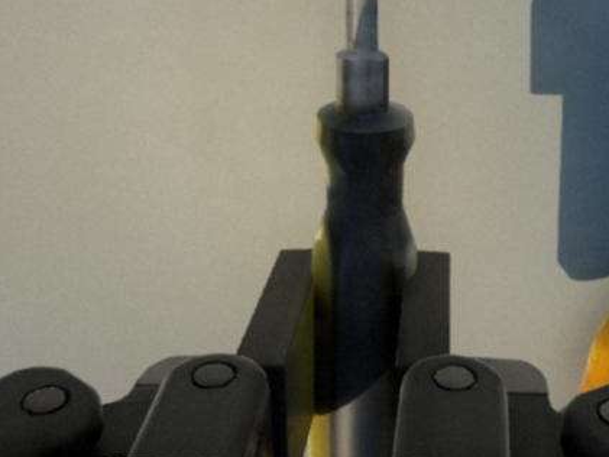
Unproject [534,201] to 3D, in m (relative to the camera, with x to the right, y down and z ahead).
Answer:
(0.047, -0.005, 0.203)

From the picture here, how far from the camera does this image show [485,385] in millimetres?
114

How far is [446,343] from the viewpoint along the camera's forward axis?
0.429ft

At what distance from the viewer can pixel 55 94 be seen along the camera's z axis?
21.1 cm

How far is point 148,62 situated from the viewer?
0.673 feet

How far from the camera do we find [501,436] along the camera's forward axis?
10.5 cm

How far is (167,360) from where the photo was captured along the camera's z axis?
0.137 m

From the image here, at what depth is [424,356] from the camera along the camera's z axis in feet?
0.420

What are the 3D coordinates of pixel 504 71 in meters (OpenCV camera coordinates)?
(0.040, -0.031, 0.193)

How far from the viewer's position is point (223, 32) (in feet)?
0.655

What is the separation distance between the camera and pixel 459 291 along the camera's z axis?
0.699 feet

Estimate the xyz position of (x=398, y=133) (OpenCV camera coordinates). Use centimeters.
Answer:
(1.3, -1.3, 14.0)
